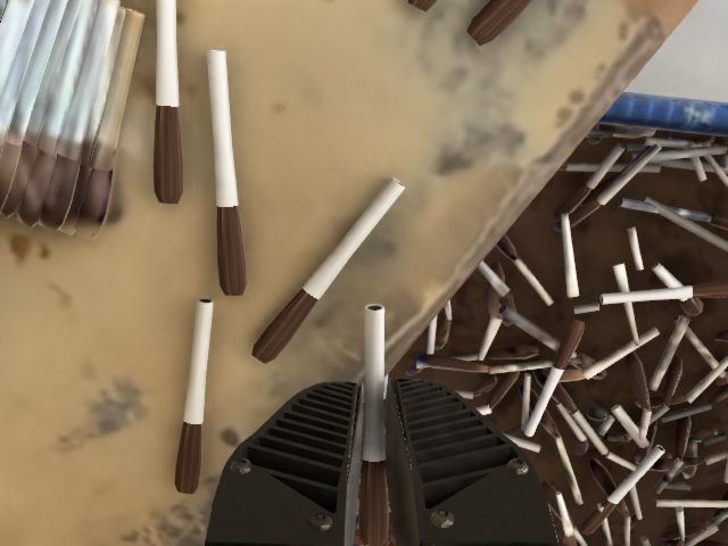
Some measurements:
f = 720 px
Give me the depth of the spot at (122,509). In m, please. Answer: 0.233 m
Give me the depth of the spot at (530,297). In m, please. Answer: 0.361 m
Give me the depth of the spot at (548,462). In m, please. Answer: 0.392 m
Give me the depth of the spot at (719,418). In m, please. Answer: 0.370 m
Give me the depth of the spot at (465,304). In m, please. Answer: 0.372 m
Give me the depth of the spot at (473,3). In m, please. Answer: 0.181 m
